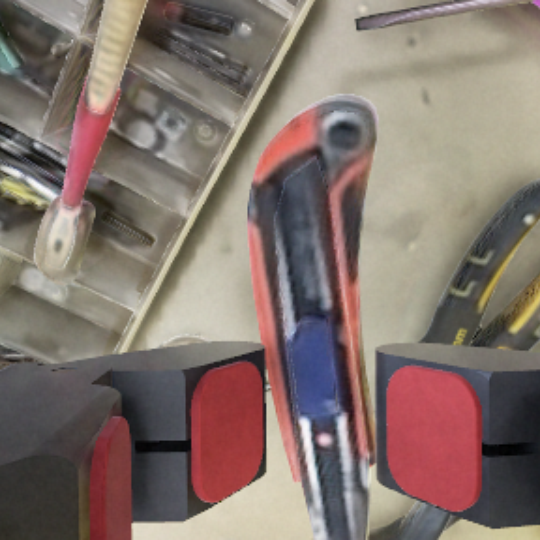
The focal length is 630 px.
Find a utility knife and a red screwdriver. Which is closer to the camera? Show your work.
Utility knife: pixel (287, 265), depth ≈ 17.7 cm
Red screwdriver: pixel (413, 15), depth ≈ 21.1 cm
Comparison: 17.7 < 21.1
Answer: utility knife
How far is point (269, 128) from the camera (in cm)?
26.3
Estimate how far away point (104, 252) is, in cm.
27.2
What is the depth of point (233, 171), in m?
0.27
